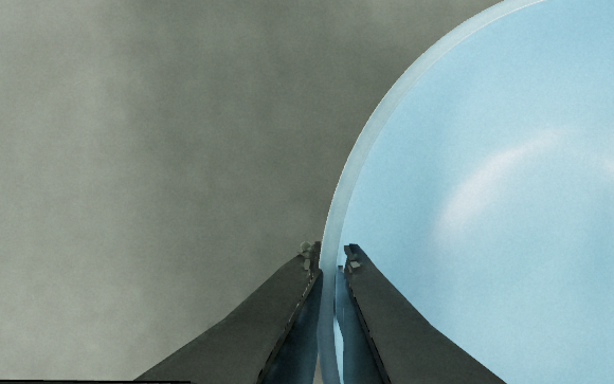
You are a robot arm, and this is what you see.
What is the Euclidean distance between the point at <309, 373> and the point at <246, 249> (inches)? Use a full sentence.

The point at <246, 249> lies at a distance from the point at <309, 373> of about 4.3 in.

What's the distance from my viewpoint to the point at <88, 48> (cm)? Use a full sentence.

Along the camera's viewing axis, the point at <88, 48> is 22.5 cm out.

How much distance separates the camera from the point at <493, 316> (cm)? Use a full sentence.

From the viewpoint of this photo, the point at <493, 316> is 17.7 cm away.

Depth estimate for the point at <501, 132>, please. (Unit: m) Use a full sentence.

The point at <501, 132> sits 0.175 m from the camera.

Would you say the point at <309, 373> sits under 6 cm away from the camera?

no

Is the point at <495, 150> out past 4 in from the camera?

yes

